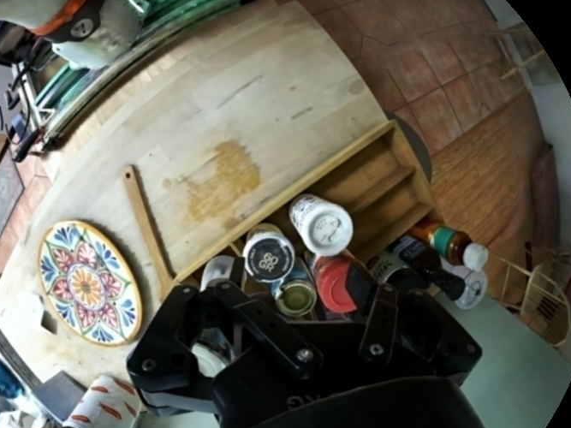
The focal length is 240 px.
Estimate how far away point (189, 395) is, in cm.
6.4
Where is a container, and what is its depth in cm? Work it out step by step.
Pixel: (336, 234)
Opposite edges: (300, 235), (343, 208)
Apparent size = √((343 − 300)² + (235 − 208)²) = 51 px
True size ≈ 4.8 cm
Depth = focal length × true size ÷ apparent size = 240 × 4.8 ÷ 51 = 22.6 cm
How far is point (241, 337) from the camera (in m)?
0.095
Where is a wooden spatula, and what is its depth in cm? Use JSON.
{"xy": [139, 204], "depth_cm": 32.8}
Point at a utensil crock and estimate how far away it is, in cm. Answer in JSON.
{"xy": [119, 414], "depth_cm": 36.7}
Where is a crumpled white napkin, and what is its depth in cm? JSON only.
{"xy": [32, 311], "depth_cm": 40.2}
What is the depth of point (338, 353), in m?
0.076
